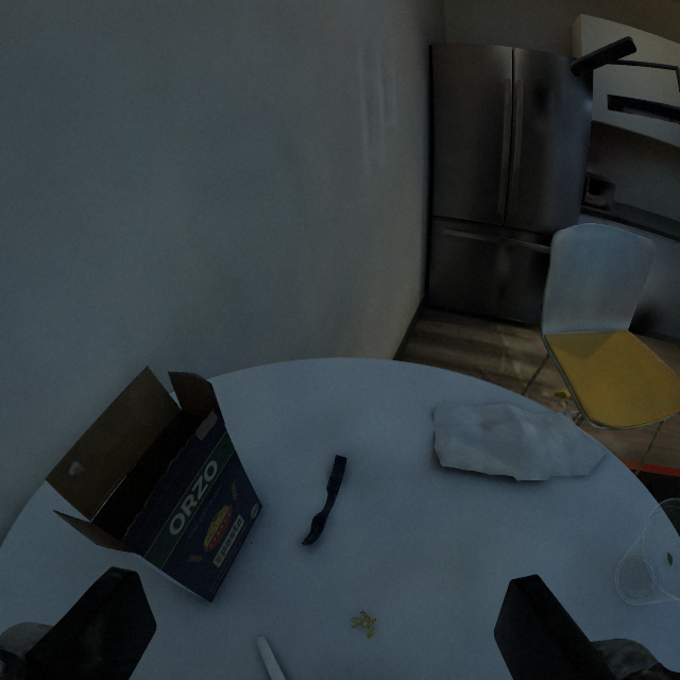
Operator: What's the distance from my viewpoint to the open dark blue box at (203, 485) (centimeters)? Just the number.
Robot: 21.3
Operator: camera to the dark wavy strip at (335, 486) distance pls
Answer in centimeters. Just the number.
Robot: 32.1
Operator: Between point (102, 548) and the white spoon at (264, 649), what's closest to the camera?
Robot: white spoon at (264, 649)
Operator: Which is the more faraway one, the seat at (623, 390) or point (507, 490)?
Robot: seat at (623, 390)
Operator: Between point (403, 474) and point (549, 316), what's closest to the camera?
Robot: point (403, 474)
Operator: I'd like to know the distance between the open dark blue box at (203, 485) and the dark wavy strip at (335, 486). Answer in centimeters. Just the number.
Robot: 14.5
